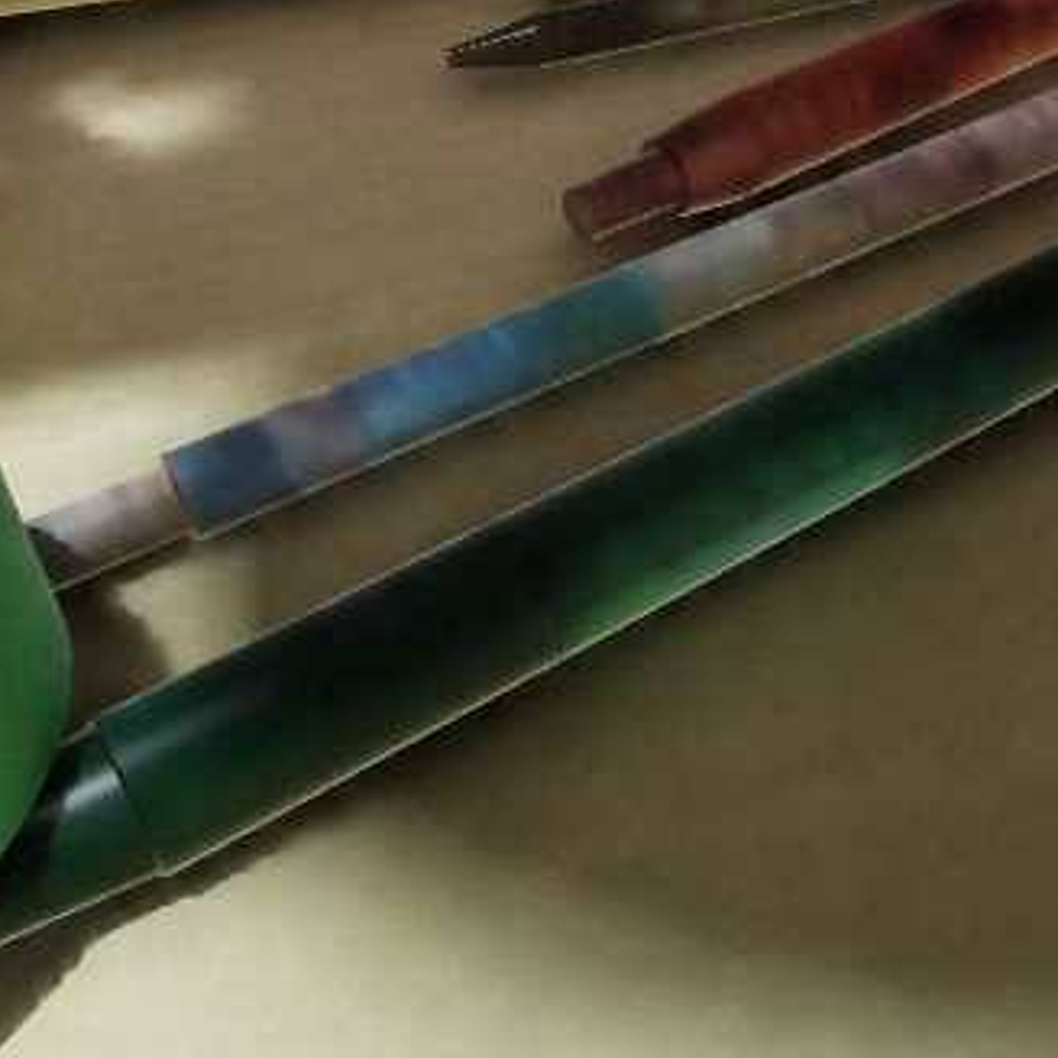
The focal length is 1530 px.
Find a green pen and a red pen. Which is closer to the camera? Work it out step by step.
Green pen: pixel (263, 732), depth ≈ 10.4 cm
Red pen: pixel (1001, 27), depth ≈ 19.1 cm
Comparison: 10.4 < 19.1
Closer to the camera: green pen
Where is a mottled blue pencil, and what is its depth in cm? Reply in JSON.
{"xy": [706, 270], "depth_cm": 15.4}
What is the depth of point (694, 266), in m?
0.153
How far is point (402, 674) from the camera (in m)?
0.108
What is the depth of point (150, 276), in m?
0.181
